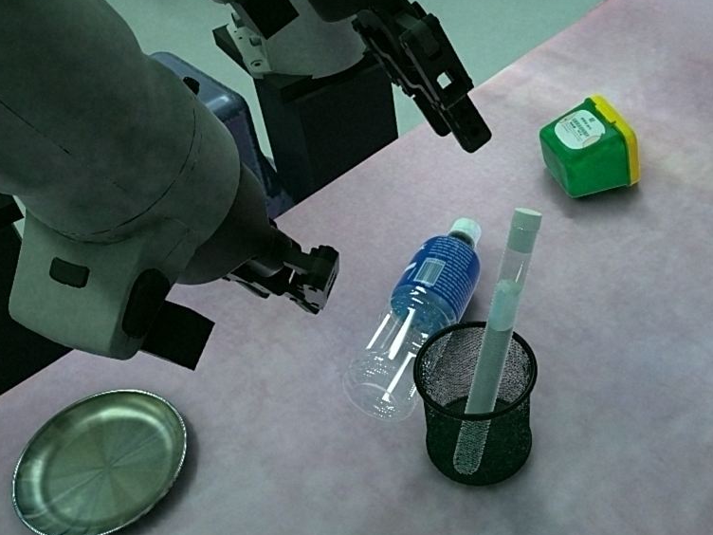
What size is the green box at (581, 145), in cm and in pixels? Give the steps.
Real span: about 9.2 cm
Opposite edges: (561, 115), (611, 188)
Span in pixels = sqrt((611 - 561)^2 + (188 - 115)^2) = 88 px
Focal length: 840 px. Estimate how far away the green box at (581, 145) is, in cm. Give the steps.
Depth = focal length * real span / span in pixels = 840 * 9.2 / 88 = 87.8 cm
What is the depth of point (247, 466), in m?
0.67
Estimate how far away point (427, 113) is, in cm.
62.5
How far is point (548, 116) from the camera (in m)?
0.98
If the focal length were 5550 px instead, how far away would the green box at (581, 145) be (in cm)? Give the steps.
Depth = focal length * real span / span in pixels = 5550 * 9.2 / 88 = 580.2 cm
